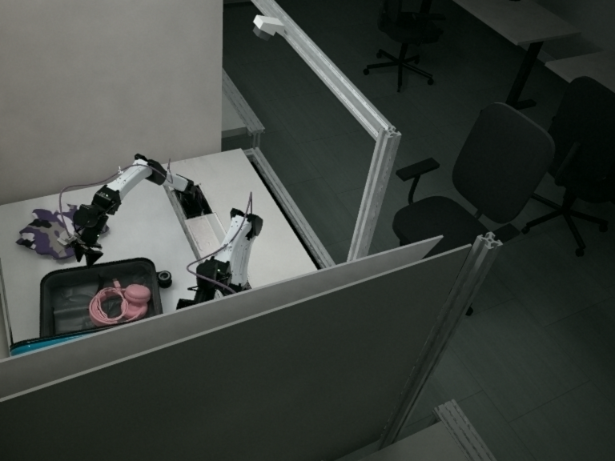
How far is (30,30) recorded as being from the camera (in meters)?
1.948

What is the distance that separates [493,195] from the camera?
2.892 metres

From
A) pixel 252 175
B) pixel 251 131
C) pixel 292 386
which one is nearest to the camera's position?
pixel 292 386

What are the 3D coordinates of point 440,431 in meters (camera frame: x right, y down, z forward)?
(0.449, 0.683, 1.867)

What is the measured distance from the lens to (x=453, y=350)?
9.895 ft

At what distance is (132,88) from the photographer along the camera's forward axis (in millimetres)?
2287

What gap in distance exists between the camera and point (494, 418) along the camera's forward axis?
9.040 ft

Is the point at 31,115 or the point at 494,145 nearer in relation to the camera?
the point at 31,115

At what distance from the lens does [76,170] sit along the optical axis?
96.35 inches

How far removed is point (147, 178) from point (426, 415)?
175.3 cm

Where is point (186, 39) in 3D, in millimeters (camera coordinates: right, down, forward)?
(-494, -777, 2241)

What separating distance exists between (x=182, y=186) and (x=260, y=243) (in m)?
0.407

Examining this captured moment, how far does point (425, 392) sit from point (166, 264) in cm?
148.3

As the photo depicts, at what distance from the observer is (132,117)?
2.383 metres

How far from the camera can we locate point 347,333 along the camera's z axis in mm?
1213

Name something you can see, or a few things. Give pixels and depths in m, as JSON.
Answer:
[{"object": "pink headphones", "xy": [133, 299], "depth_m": 1.985}]

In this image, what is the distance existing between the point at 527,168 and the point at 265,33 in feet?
5.319

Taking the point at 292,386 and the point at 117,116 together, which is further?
the point at 117,116
